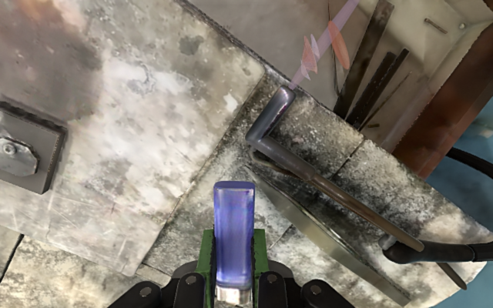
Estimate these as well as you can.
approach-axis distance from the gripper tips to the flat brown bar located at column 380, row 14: 250 millimeters
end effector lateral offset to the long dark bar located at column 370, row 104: Right: 207 millimeters
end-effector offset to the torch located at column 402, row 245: Right: 148 millimeters, then down: 42 millimeters, then forward: 48 millimeters
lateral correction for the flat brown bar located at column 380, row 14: Right
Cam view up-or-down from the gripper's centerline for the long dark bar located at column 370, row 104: Up
